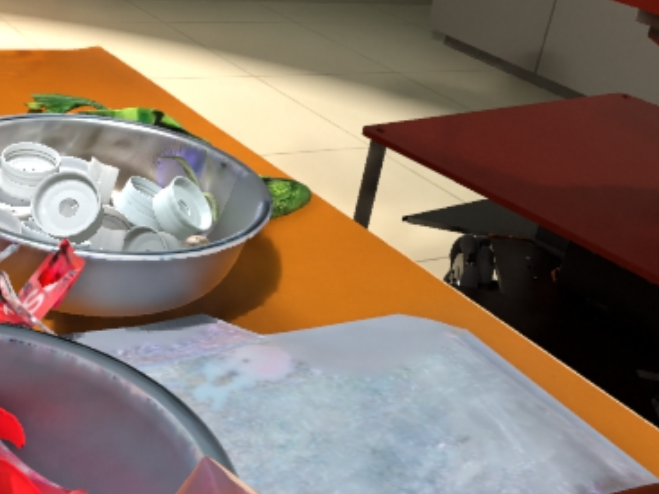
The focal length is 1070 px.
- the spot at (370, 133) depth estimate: 123.1 cm.
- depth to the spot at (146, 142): 86.2 cm.
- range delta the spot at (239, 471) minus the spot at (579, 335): -60.5 cm.
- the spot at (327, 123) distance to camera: 212.8 cm.
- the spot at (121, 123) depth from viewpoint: 86.0 cm.
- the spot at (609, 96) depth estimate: 159.2 cm.
